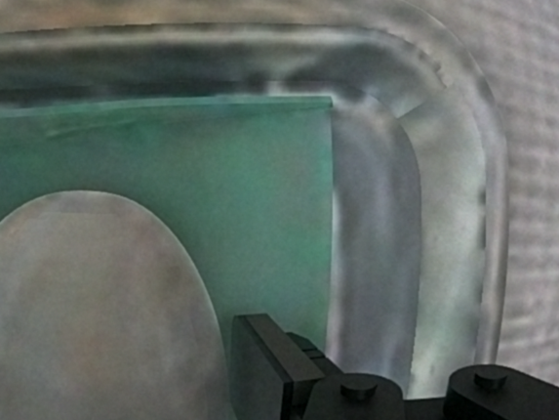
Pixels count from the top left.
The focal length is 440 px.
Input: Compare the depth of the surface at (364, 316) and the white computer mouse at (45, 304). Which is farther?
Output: The surface at (364, 316)
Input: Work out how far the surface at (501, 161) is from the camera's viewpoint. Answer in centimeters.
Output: 10.1cm
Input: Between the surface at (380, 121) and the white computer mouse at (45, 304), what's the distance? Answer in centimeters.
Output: 8.8cm
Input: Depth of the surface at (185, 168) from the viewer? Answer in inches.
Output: 3.8in
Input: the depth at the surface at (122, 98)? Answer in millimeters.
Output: 92mm
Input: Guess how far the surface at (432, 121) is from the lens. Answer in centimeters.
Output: 10.6cm
